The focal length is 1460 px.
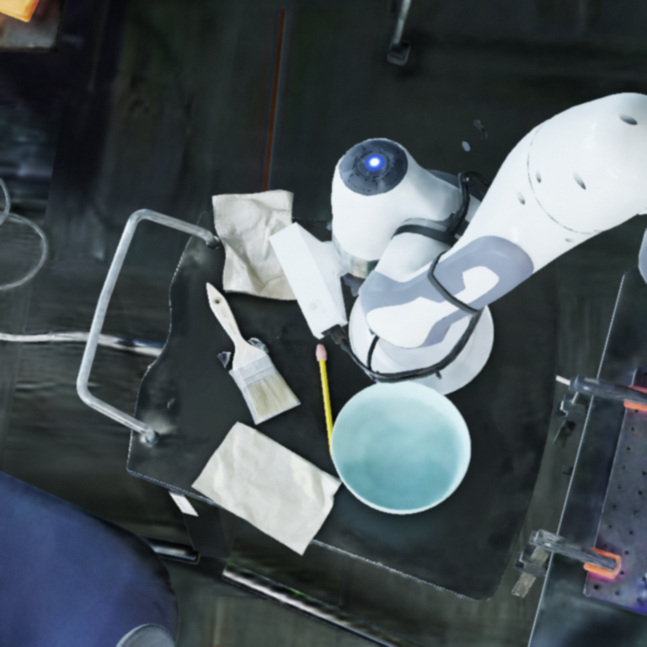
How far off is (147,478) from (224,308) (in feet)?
0.81

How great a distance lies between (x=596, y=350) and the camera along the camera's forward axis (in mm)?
2672

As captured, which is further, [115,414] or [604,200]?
[115,414]

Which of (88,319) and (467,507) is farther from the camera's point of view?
(88,319)

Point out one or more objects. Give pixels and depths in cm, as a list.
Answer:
- beige rectangular sheet (289, 512): 181.7 cm
- yellow writing implement (321, 353): 189.4 cm
- paintbrush (255, 371): 188.3 cm
- teal bowl (416, 465): 184.5 cm

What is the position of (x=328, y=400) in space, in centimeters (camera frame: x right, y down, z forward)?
(0.7, 9.9, 187.4)

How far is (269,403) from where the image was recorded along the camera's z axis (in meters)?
1.87

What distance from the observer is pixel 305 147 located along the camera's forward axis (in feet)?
9.32

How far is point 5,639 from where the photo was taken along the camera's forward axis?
6.549ft

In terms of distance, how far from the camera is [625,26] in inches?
116.53

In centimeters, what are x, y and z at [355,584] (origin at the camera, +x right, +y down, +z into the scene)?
(5.4, 44.5, 249.5)

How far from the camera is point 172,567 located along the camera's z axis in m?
2.50

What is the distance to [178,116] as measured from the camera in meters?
2.87

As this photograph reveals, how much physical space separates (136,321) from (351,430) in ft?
3.08

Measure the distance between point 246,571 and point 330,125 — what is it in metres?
0.93

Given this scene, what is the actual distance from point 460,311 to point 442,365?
20.1 centimetres

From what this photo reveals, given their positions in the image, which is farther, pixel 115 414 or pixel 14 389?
pixel 14 389

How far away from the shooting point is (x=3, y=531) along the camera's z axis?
206.3 centimetres
